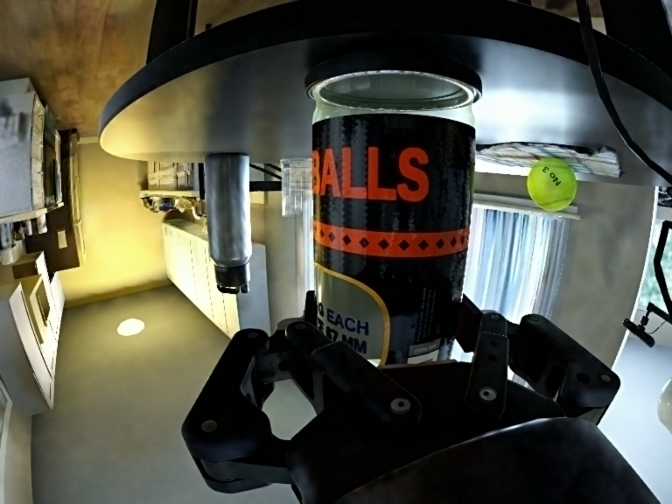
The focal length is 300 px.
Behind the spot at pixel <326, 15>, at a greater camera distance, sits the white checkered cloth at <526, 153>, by 22.6 cm.
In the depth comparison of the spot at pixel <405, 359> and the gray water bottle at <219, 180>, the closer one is the spot at pixel <405, 359>.
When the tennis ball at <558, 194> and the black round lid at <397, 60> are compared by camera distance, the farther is the tennis ball.
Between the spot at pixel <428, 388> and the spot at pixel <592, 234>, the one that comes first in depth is the spot at pixel <428, 388>.
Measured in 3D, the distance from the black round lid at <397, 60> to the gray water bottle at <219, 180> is 47.2 cm.
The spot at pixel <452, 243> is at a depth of 10.9 cm.
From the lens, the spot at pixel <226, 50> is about 9.2 cm away.
